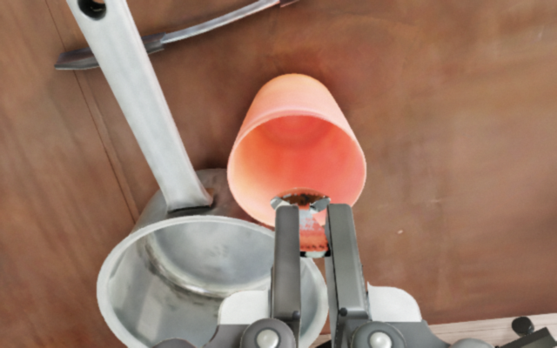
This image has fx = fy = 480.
Input: Which is farther away in this picture, point 171,21 or point 502,214?
(A) point 502,214
(B) point 171,21
Output: (A)
Input: Which is farther away in this picture, point 266,345 or point 23,346?
(A) point 23,346
(B) point 266,345
Output: (A)
Input: Which is farther away in this picture, point 117,134 or point 332,209?
(A) point 332,209
(B) point 117,134
Output: (B)
Input: Estimate how far from the lens point 119,115 is.
(A) 335 mm
(B) 218 mm
Output: (A)
